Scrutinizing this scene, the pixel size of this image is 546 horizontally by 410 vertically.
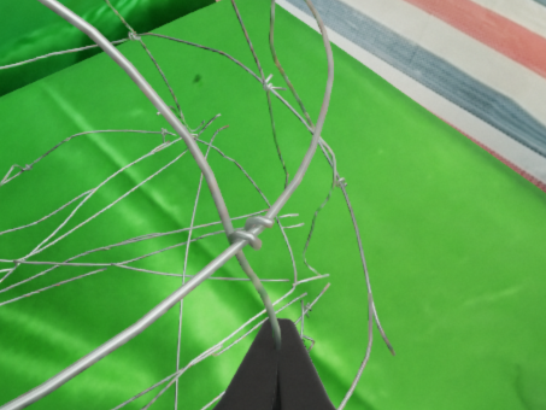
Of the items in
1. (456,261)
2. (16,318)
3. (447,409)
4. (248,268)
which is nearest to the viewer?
(248,268)

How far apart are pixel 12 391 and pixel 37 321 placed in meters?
0.035

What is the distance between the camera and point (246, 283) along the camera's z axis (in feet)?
0.928

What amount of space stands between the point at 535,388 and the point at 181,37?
0.358 m

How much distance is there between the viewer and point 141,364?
0.256 metres

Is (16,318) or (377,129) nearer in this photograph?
(16,318)

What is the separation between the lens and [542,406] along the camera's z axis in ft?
0.816

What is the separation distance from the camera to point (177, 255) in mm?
293

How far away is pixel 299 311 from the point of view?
0.898 ft

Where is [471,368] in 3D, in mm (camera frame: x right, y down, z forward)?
(104, 85, 258)

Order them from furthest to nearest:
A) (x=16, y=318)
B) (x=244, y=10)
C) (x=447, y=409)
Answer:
(x=244, y=10) > (x=16, y=318) > (x=447, y=409)

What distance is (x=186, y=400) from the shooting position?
0.809ft

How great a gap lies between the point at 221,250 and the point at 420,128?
0.571 feet

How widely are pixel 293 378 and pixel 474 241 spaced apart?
25.3cm

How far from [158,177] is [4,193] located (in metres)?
0.095

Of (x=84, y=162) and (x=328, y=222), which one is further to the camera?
(x=84, y=162)

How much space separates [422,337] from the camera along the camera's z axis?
267mm

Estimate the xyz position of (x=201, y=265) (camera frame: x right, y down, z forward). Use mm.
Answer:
(-41, 35, 289)

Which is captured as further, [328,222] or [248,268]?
[328,222]

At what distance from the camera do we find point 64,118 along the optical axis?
35.8 centimetres

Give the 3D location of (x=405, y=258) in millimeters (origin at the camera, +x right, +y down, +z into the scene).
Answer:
(80, 32, 294)

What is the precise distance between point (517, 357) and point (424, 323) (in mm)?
51

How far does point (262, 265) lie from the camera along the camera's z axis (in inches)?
11.40
